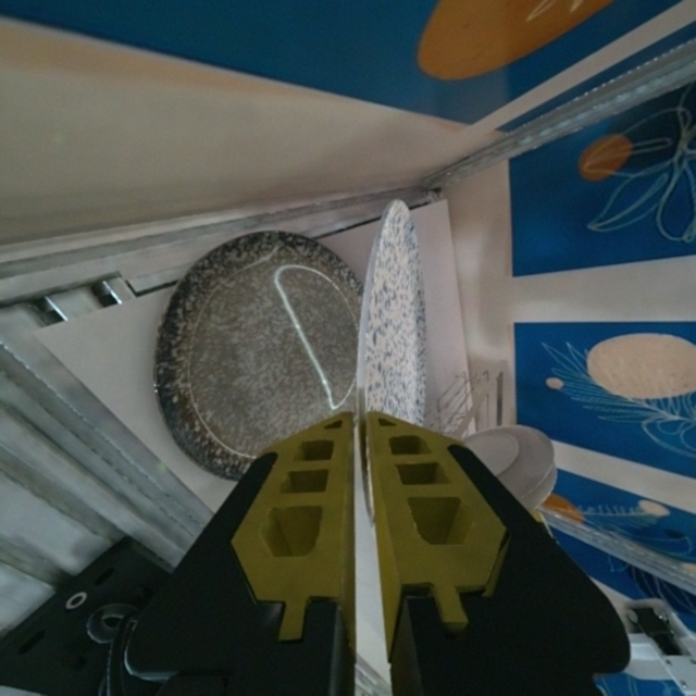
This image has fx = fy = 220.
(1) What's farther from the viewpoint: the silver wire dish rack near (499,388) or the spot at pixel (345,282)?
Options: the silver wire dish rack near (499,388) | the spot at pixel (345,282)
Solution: the silver wire dish rack near (499,388)
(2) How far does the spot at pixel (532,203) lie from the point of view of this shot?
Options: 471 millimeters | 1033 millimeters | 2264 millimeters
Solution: 471 millimeters
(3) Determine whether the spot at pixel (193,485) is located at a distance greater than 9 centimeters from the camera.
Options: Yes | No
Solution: Yes
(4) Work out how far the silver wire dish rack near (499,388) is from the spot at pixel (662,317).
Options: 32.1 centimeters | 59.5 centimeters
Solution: 32.1 centimeters
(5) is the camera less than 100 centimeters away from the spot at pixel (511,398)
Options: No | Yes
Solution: Yes
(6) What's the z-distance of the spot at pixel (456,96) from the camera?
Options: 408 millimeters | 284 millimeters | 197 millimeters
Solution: 197 millimeters
